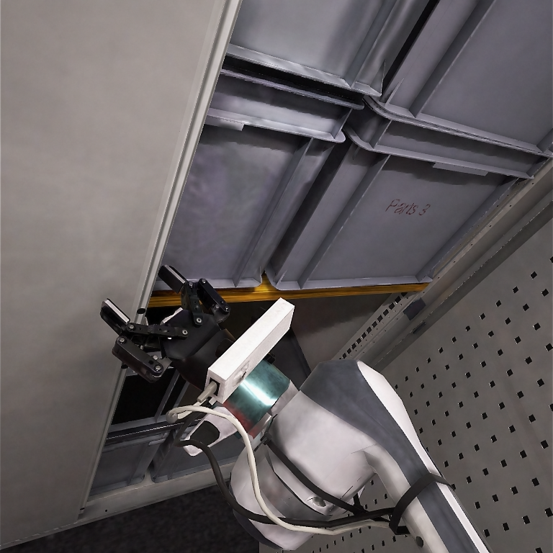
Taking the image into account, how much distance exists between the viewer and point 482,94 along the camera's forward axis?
0.515 m

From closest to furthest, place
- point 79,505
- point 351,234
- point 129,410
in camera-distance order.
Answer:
point 351,234, point 129,410, point 79,505

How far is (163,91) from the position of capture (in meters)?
0.320

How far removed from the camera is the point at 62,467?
0.843 m

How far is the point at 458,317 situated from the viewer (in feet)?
2.599

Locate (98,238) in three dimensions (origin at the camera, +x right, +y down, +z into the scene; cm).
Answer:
(-17.8, -3.8, 41.1)

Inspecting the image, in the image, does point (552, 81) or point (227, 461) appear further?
point (227, 461)

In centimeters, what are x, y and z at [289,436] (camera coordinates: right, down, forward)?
(1.1, 13.6, 35.0)

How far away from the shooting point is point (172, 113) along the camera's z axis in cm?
33.6

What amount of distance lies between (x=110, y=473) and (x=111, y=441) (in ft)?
1.041

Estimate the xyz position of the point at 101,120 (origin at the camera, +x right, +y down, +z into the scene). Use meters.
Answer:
(-0.136, -0.121, 0.320)

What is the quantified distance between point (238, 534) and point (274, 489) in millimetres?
1281

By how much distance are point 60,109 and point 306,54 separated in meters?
0.223

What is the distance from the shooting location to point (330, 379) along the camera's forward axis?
345 mm

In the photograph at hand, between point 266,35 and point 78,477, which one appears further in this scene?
point 78,477

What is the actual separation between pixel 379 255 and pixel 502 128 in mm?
261

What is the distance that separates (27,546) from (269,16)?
4.794 ft

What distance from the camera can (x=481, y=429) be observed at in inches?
26.80

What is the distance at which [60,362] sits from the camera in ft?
1.816

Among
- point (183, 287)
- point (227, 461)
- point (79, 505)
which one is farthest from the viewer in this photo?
point (227, 461)

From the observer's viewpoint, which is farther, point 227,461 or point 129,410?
point 227,461

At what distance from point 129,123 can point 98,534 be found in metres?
1.359

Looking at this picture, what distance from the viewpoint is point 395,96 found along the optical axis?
0.468m
